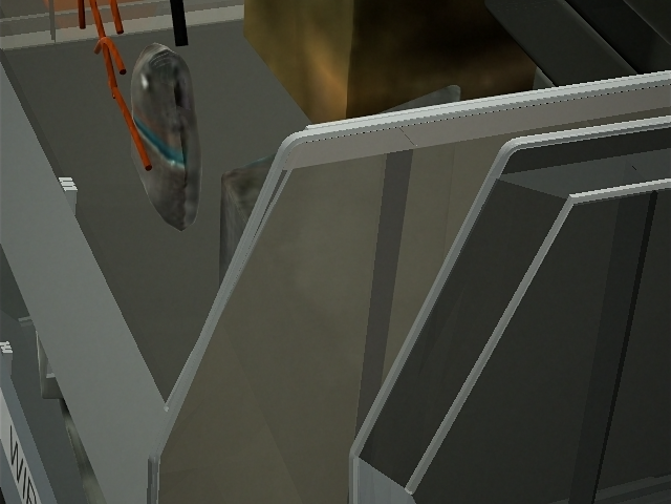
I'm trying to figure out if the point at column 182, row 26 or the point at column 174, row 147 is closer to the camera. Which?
point at column 174, row 147
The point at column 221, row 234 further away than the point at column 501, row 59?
No
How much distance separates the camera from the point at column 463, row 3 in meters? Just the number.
0.454
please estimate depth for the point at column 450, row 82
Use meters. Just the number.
0.469
